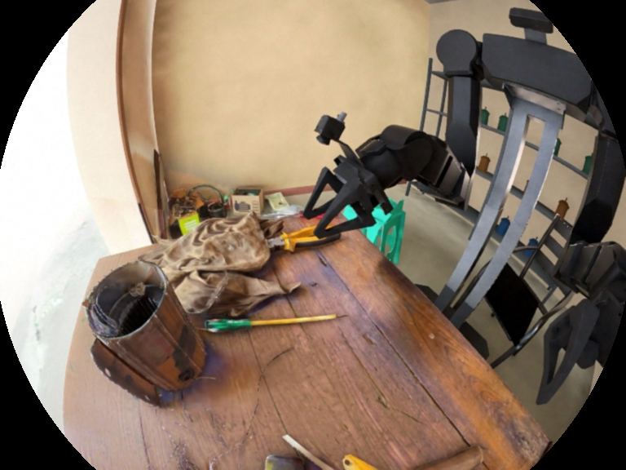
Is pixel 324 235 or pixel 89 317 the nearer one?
pixel 89 317

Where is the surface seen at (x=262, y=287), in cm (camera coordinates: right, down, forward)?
(-8.8, 9.0, 36.5)

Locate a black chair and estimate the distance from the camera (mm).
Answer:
(509, 294), 805 mm

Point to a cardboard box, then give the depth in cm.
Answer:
(253, 195), 206.2 cm

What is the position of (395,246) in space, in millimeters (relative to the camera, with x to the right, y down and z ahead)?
(603, 86, 1528)

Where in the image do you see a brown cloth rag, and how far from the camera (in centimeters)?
(201, 257), 36.6 centimeters

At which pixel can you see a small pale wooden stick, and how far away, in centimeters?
[304, 452], 16.5 centimeters

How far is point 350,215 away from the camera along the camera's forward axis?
4.665ft

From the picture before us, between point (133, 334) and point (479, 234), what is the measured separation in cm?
77.3

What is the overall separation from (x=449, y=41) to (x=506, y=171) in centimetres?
36.6

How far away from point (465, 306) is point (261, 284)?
0.677 metres

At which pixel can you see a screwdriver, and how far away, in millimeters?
(215, 326), 292 millimeters

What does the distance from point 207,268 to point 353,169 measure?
28.2cm

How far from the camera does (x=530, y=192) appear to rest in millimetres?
359

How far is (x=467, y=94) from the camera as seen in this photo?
13.67 inches

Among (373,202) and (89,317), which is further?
(373,202)

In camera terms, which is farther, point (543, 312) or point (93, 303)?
point (543, 312)

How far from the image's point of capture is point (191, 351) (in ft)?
0.714

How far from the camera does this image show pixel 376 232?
1.319m

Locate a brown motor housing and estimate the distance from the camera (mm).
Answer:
(160, 356), 169 mm

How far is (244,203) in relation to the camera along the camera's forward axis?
2.067 m

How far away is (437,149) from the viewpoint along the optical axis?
26.7 centimetres

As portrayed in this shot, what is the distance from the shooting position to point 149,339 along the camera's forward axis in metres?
0.153
